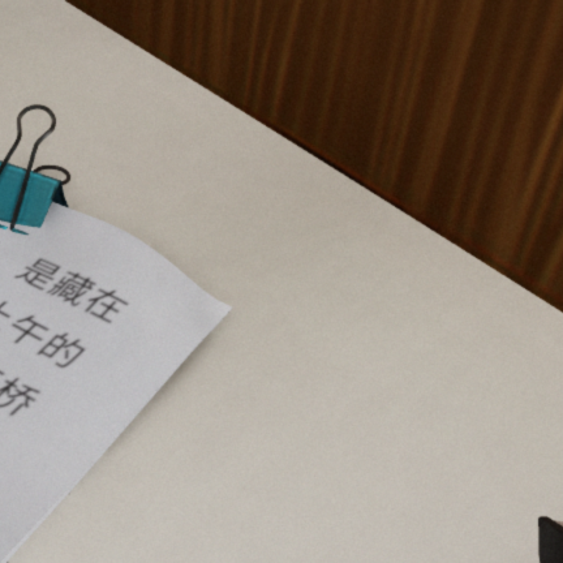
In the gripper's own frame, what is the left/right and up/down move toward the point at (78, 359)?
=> It's 4.0 centimetres to the left and 2.8 centimetres down in the gripper's frame.
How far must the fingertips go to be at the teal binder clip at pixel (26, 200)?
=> Close to 29.2 centimetres.
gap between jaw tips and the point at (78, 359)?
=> Close to 22.5 centimetres.
